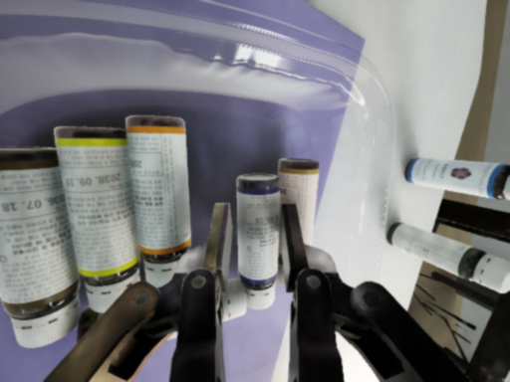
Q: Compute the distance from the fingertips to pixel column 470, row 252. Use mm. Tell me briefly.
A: 156mm away.
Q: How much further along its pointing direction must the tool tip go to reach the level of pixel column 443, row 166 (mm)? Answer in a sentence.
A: It's 58mm.
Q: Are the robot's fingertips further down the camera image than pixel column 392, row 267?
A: No.
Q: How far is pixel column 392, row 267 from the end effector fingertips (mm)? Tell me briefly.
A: Close to 183mm.
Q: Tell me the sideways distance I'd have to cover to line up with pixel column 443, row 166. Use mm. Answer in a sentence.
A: I'd say 144mm to the right.
